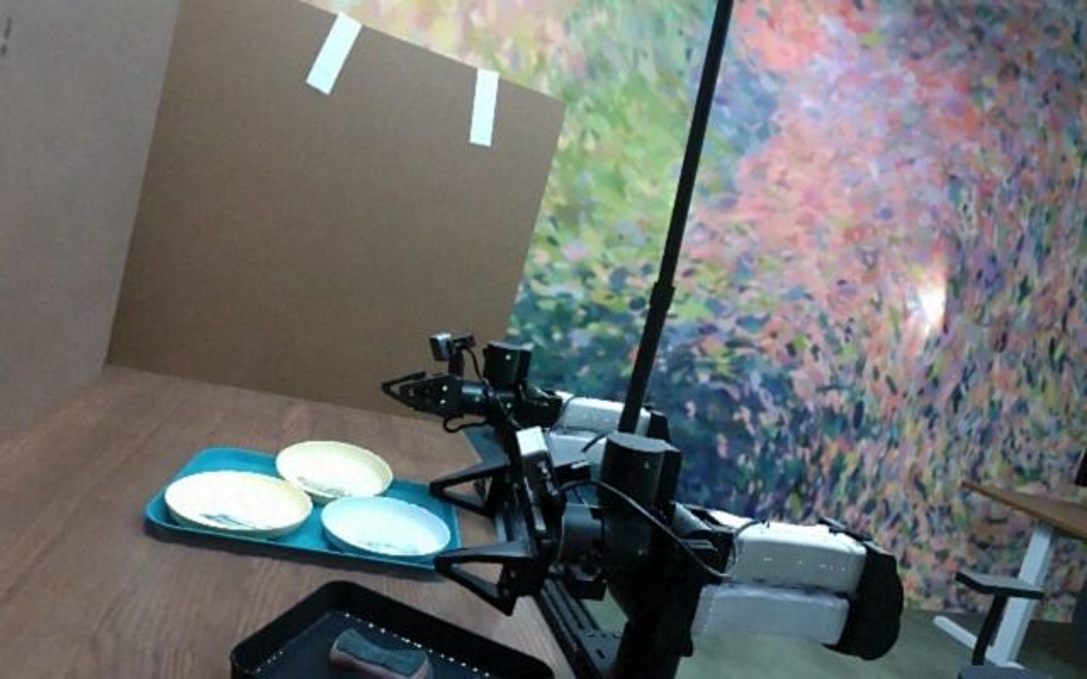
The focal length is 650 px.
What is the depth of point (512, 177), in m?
1.595
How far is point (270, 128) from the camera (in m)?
1.409
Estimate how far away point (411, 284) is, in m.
1.564
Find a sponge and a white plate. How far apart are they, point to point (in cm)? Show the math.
Sponge: at (352, 659), depth ~ 62.5 cm
White plate: at (403, 521), depth ~ 99.7 cm
Offset across the image ~ 4.2 cm
Depth offset = 99.7 - 62.5 = 37.2 cm
Distance = sqrt(offset across the image**2 + depth offset**2) = sqrt(4.2**2 + 37.2**2) = 37.4 cm
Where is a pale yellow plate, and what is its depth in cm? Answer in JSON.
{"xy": [277, 508], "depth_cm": 92.6}
